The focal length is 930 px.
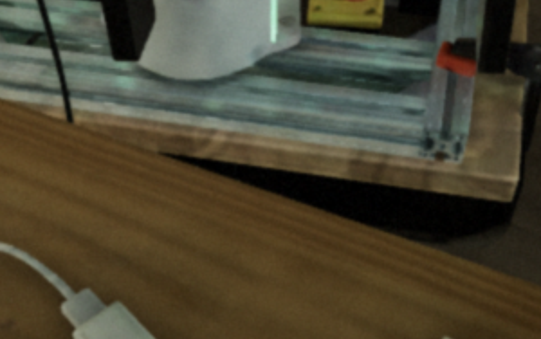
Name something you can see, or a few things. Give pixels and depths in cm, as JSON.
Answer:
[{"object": "white charging cable", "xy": [85, 311], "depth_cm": 38.1}]

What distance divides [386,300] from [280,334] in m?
0.050

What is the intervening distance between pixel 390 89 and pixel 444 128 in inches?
3.14

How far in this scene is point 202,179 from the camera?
45.8 centimetres

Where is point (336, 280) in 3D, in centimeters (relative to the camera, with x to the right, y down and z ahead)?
(3.0, 5.0, 41.8)

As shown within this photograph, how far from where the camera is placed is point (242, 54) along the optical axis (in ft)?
2.692

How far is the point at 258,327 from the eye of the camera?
40.1 centimetres

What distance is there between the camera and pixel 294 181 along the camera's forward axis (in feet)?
2.934

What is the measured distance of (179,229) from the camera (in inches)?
17.20

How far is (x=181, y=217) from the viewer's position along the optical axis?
0.442m

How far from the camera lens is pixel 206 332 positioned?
0.399 meters

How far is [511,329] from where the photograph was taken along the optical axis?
1.314 feet

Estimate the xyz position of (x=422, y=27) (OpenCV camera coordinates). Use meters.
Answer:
(0.148, -0.138, 0.928)

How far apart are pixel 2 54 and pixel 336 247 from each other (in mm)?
533
